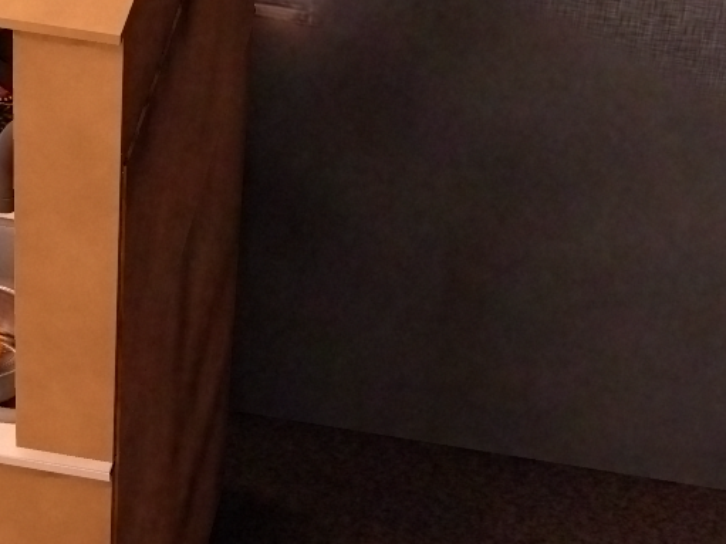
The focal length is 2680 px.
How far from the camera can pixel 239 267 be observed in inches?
116.41

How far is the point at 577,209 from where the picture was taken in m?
2.83

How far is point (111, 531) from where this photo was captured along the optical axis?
7.189ft

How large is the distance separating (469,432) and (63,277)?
3.678ft

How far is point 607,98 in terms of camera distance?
273.7 cm

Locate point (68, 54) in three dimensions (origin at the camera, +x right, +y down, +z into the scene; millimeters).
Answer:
(-207, -153, 1876)

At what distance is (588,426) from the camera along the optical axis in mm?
3032

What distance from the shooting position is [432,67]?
2743 mm

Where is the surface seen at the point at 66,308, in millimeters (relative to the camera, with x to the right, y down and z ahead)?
(-226, 28, 2035)

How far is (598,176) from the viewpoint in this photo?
280.3 cm

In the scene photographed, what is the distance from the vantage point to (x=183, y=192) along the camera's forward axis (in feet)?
7.49

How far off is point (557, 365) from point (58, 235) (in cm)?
109.4

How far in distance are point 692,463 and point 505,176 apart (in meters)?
0.45

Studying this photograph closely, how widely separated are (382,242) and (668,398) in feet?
1.21

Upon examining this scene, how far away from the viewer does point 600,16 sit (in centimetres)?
267.3

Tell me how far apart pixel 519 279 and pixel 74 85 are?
1090 mm

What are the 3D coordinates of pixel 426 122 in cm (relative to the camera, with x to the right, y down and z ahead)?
(6.7, -15.5, 279.0)

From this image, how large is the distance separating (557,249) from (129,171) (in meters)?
0.99
